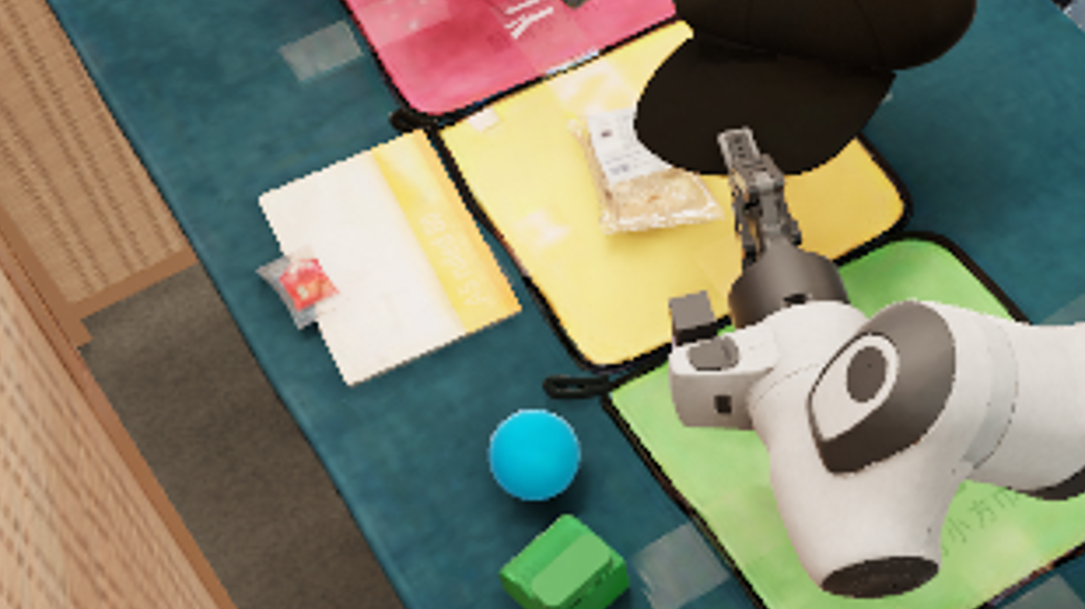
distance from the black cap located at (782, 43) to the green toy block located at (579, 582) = 1.3 feet.
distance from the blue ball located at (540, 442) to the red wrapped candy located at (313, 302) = 0.8 feet.
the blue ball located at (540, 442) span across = 0.2 feet.
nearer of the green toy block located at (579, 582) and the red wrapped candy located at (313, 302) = The green toy block.
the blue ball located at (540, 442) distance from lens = 4.2 feet.
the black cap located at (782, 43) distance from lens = 4.2 feet.
